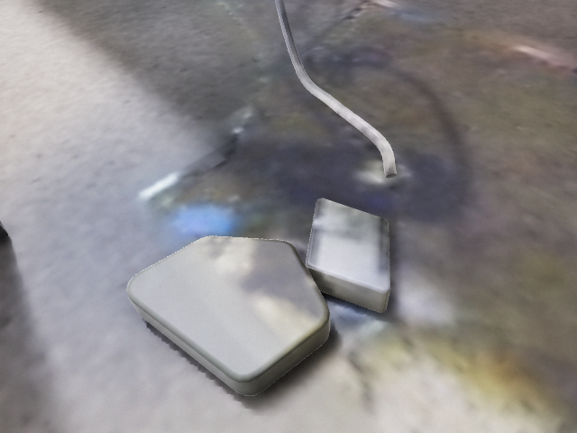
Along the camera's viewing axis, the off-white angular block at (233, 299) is 24.5 cm out.
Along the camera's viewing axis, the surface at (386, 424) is 21.9 cm out.
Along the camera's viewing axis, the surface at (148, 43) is 52.7 cm out.
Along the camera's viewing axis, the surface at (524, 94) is 40.1 cm out.
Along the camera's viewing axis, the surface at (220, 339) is 22.9 cm out.
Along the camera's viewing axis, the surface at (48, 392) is 24.3 cm out.
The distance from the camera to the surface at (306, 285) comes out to 24.8 cm.
